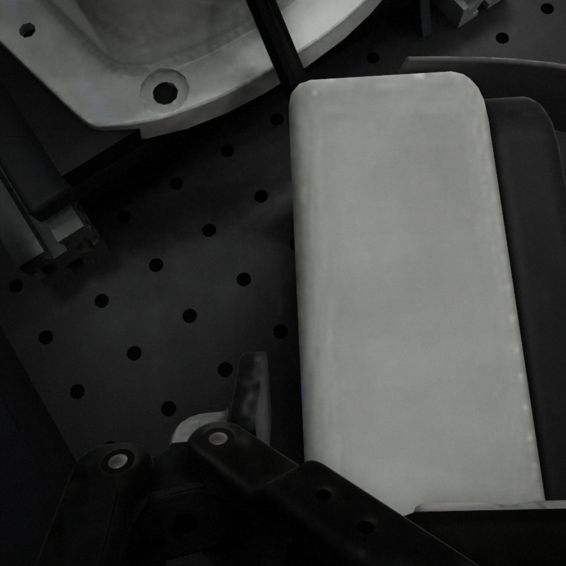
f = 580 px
Where along the depth axis is pixel column 143, row 365, counting from the camera? -> 0.221 m
how far pixel column 446, row 506 from pixel column 113, row 551 -> 0.053 m
Compare the depth of pixel column 113, row 551 and pixel column 353, row 143; which is closer to the camera? -> Pixel column 113, row 551
Now determine: pixel column 13, row 435 or pixel column 357, row 502, which is farther from the camera? -> Pixel column 13, row 435
Estimate the distance that separates pixel column 143, row 365 and pixel column 13, row 435. -> 0.061 m
